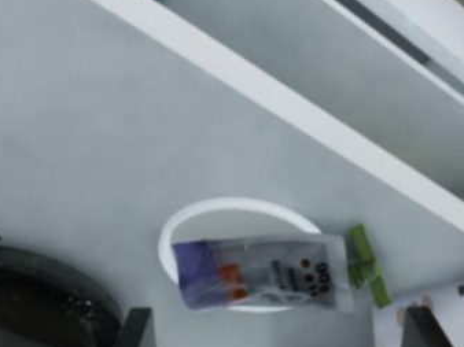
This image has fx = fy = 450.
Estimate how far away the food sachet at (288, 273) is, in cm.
28.6
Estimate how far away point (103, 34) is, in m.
0.21
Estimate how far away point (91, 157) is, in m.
0.26
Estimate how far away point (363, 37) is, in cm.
40.4
